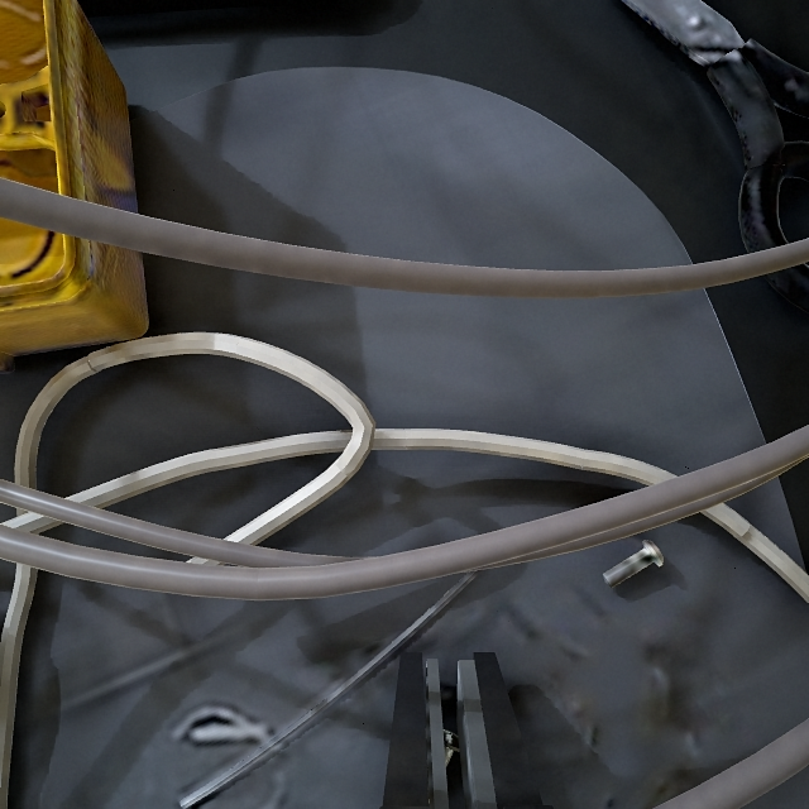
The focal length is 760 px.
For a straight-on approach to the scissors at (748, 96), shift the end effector 0.065 m right and 0.112 m up.
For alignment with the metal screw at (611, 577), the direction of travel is right.
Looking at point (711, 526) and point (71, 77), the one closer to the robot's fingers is point (711, 526).
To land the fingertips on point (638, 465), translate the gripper 0.037 m right, 0.041 m up and 0.013 m forward.
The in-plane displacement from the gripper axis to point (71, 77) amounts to 0.064 m left and 0.110 m up.
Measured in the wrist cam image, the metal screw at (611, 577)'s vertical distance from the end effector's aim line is 0.019 m up.
